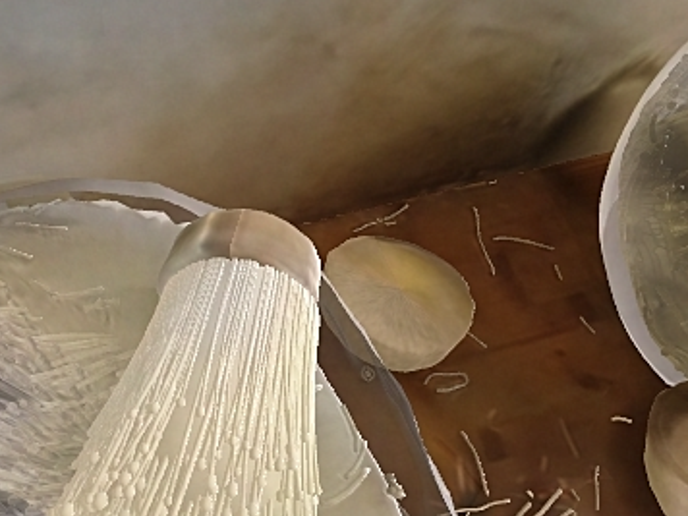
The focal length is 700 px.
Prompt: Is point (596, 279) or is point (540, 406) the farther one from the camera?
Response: Point (596, 279).

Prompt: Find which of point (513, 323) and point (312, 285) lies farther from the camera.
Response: Point (513, 323).

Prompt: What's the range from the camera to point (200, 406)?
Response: 8.1 in.

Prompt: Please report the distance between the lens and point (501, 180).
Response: 19.9 in.

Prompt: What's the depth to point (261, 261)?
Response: 10.4 in.

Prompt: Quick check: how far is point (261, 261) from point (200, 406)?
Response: 2.9 in.

